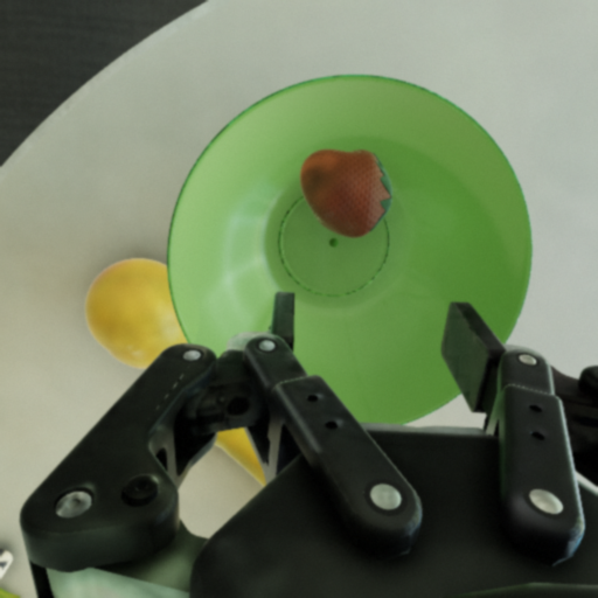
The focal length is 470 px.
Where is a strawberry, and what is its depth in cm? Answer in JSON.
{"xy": [354, 200], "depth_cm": 23.2}
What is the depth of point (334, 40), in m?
0.253
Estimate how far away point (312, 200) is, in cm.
23.8
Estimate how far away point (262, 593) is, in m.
0.066
